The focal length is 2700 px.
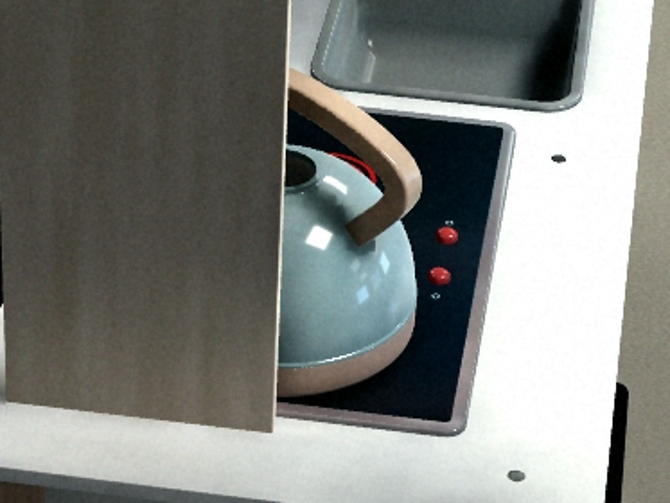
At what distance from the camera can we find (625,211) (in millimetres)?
1364

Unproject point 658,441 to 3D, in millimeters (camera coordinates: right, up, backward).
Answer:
(303, -177, -2529)

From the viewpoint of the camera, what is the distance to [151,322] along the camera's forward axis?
3.847 ft

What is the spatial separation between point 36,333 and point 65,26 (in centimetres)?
15.6

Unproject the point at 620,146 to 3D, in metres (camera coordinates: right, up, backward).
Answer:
(0.150, 0.055, -1.416)

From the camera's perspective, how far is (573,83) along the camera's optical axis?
1.464 metres

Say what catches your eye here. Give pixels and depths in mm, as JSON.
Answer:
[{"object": "grey sink tub", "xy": [537, 38], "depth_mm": 1590}]

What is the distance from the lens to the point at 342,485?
3.832ft

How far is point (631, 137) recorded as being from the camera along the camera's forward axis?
1.425 metres

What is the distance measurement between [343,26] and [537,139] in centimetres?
17.1

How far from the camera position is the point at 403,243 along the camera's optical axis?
1.236 m

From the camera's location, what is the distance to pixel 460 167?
4.545ft

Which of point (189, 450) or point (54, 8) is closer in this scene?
point (54, 8)

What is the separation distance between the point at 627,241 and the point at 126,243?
30.1cm

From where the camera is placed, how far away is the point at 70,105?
3.667ft

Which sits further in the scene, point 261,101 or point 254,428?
point 254,428

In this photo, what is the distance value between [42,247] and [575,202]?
1.068 feet
